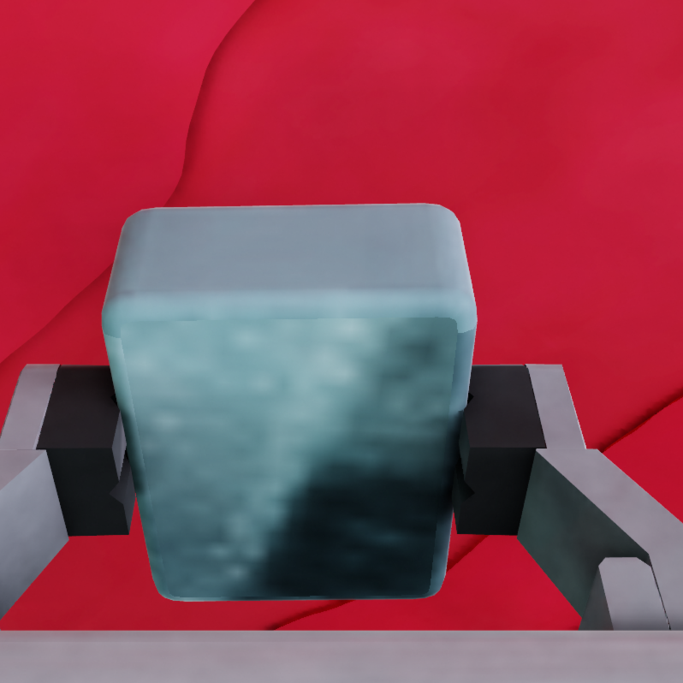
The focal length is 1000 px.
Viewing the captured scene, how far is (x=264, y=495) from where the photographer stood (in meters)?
0.14

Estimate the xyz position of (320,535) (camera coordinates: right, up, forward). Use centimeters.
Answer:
(-0.3, -2.8, 14.6)

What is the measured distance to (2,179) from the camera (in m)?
0.19

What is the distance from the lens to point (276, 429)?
0.13 meters

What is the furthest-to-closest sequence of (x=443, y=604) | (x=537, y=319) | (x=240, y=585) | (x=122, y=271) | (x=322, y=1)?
(x=443, y=604) > (x=537, y=319) > (x=322, y=1) > (x=240, y=585) > (x=122, y=271)

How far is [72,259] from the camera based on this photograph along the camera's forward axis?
209 millimetres

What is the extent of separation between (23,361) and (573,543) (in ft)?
0.51

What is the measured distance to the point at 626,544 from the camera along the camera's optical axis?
11.5 cm

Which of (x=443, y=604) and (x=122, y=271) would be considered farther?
(x=443, y=604)

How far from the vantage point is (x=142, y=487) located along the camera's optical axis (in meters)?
0.14

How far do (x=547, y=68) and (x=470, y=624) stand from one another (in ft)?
0.61

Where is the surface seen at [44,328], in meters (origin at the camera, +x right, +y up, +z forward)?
(-0.069, 0.003, 0.229)

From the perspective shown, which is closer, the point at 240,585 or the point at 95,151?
the point at 240,585

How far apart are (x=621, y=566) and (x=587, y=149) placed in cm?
11.0

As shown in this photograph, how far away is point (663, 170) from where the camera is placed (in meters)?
0.20

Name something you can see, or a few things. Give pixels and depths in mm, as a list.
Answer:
- small box (253, 412): 129 mm

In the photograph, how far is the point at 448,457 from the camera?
0.14 metres

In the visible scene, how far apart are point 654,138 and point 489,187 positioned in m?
0.03
